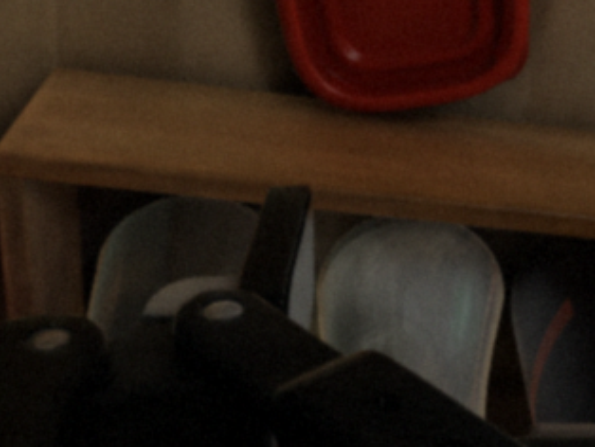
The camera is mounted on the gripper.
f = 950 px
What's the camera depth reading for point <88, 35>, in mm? The camera is 273 mm from point <88, 35>.
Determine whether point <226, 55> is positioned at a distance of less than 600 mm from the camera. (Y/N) Y
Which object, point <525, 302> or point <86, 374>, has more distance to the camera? Point <525, 302> sits farther back.
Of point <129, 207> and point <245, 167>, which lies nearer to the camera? Point <245, 167>, I think.
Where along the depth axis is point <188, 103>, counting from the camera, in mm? About 266 mm from the camera.
